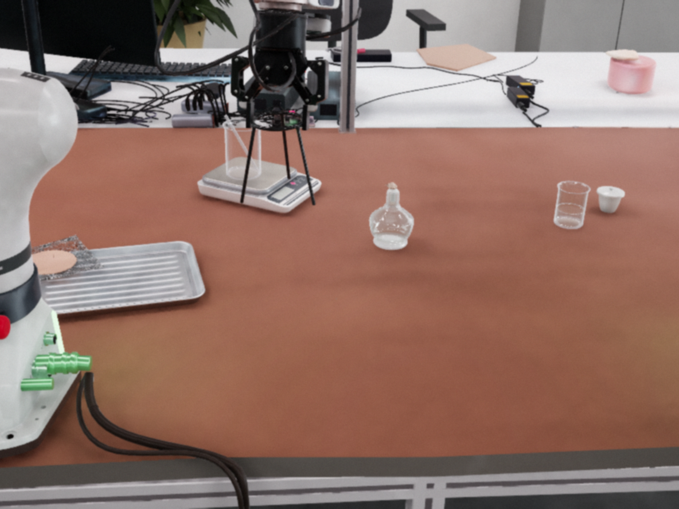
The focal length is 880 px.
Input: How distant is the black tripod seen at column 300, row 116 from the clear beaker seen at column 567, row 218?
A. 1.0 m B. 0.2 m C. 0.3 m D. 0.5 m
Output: D.
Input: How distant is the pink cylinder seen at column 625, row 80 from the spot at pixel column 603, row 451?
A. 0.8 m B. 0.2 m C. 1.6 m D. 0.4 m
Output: C.
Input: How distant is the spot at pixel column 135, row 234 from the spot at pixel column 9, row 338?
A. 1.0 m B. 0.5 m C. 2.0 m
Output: B.
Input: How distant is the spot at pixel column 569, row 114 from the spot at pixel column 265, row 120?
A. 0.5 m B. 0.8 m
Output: B.
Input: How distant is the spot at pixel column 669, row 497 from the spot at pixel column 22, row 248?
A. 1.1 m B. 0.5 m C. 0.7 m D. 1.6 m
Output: D.
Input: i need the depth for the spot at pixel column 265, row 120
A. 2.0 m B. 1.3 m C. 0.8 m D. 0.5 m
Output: A.
